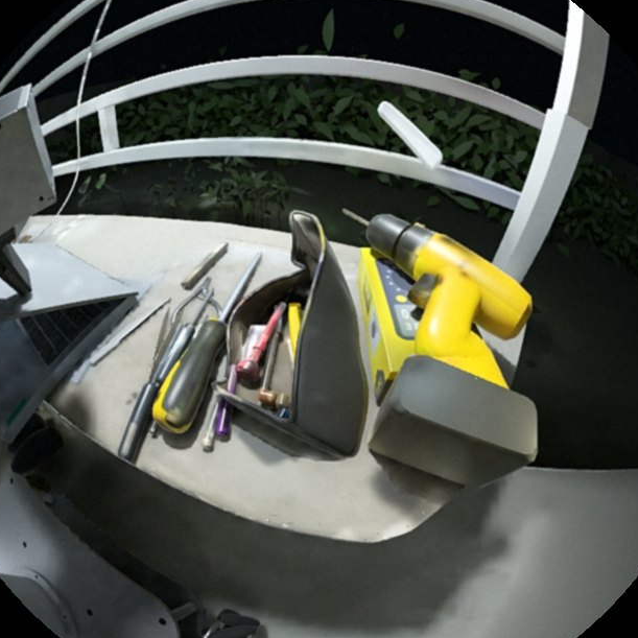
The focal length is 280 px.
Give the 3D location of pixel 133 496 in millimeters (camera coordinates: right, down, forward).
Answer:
(-495, 471, 528)

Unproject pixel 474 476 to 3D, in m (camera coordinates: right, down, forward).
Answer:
(0.110, 0.111, 0.155)

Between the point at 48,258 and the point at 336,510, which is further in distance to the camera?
the point at 48,258

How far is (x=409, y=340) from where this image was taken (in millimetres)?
215

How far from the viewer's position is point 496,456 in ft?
0.43

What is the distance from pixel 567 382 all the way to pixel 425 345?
1.39 meters

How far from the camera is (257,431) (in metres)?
0.20

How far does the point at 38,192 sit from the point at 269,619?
2.647 feet

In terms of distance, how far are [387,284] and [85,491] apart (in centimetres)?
92.8

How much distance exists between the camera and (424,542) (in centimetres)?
51.5

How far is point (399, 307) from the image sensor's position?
24.2 centimetres

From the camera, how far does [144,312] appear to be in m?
0.28

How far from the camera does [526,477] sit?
2.016ft

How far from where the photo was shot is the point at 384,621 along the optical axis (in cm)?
36.5

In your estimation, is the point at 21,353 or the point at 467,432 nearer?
the point at 467,432

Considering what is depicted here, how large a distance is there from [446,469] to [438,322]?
10.6 cm

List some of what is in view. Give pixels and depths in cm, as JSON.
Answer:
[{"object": "clear pen", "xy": [216, 405], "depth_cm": 20.7}, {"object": "narrow blade case", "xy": [192, 278], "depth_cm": 31.2}, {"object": "black tool pouch", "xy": [319, 420], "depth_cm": 18.5}, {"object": "yellow cordless drill", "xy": [426, 423], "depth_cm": 14.3}, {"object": "long black screwdriver", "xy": [143, 411], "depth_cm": 18.8}]
